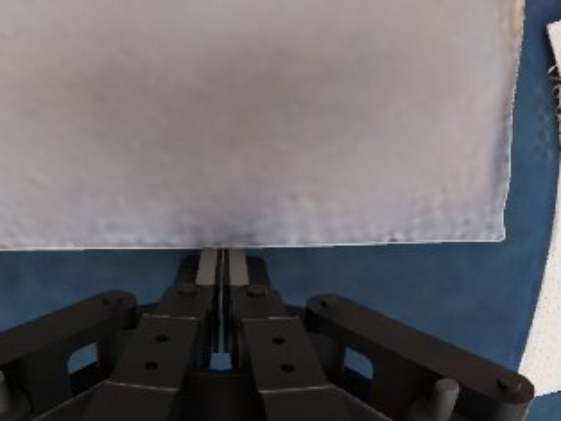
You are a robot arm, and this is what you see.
proximity winner the surface at (461,248) vs the surface at (452,124) = the surface at (452,124)
camera-nearest of the surface at (318,25) and the surface at (276,409) = the surface at (276,409)
the surface at (244,70) depth from viewpoint = 0.120 m
foreground pick, the surface at (465,269) vs the surface at (345,81) = the surface at (345,81)
the surface at (452,124) ↔ the surface at (465,269) distance = 0.102 m
